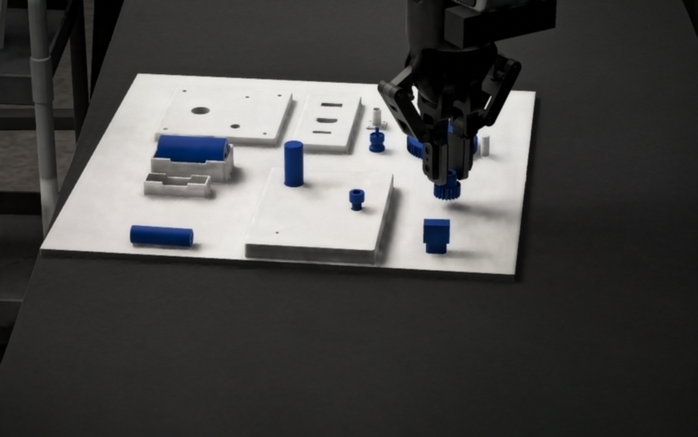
the blue rectangular block at column 435, row 236 aperture needed (metres) = 0.02
the blue peg at column 292, row 164 camera range (metres) = 1.82
the blue thin cylinder at column 165, row 236 depth (from camera) (metres) = 1.75
